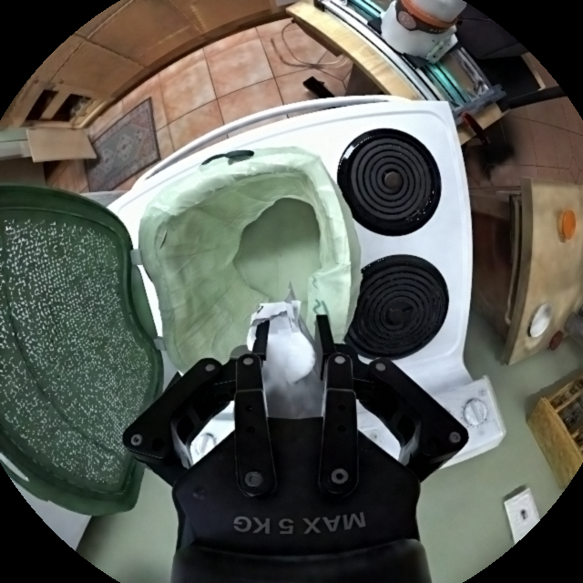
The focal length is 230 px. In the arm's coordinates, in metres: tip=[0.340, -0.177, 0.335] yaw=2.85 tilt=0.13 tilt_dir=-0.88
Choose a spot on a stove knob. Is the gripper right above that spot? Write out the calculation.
Stove knob: pixel (478, 412)
Going straight down, the gripper lands at: (308, 241)
Offset right in the picture ≈ 0.336 m
Offset up in the picture ≈ -0.240 m
Picture right, in the arm's axes = (cos(yaw), sin(yaw)) = (cos(2.85), sin(2.85)) = (-0.958, 0.287)
Picture up, in the arm's axes = (-sin(yaw), cos(yaw)) = (-0.287, -0.958)
Move = offset right × picture right + offset up × picture up = 0.336 × (-0.958, 0.287) + (-0.240) × (-0.287, -0.958) = (-0.253, 0.326) m
Goal = tip + move = (0.340, -0.177) + (-0.253, 0.326) = (0.087, 0.149) m
Distance to move = √((-0.253)² + 0.326²) = 0.413 m
Lined up (within 0.02 m)? 0.413 ≥ 0.02, so no
